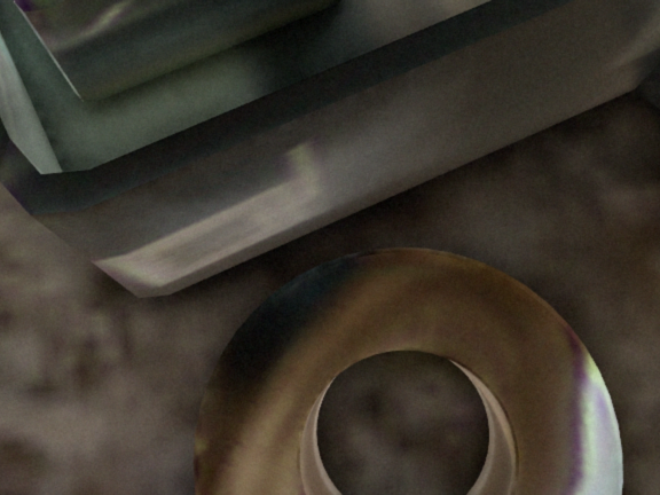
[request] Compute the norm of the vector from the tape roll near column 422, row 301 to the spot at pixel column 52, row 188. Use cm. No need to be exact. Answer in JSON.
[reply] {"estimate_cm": 5}
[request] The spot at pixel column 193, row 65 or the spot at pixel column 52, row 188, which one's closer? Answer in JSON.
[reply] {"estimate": "spot at pixel column 52, row 188"}
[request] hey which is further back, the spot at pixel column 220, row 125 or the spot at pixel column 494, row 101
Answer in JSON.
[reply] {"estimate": "spot at pixel column 494, row 101"}
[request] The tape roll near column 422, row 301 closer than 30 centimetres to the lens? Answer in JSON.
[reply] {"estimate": true}
